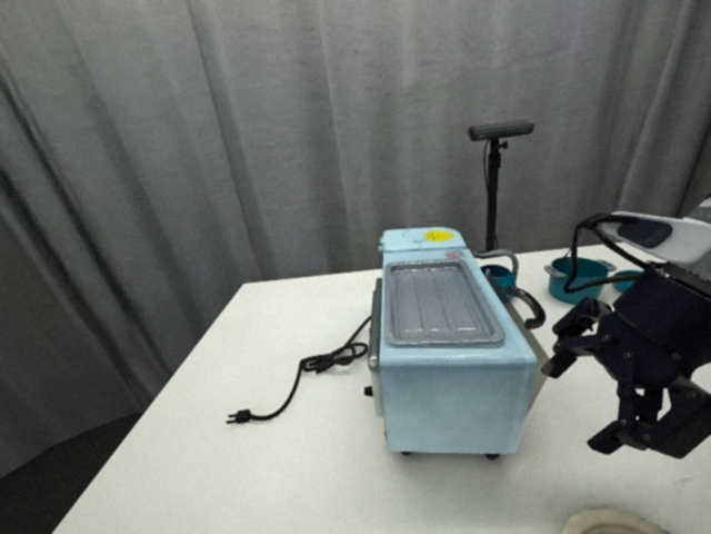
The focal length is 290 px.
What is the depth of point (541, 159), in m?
1.004
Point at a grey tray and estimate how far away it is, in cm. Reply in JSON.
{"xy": [448, 288], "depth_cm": 46.9}
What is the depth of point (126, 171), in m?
1.069
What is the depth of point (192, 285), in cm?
128.4
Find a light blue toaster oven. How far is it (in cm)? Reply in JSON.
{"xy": [492, 416], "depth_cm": 36.2}
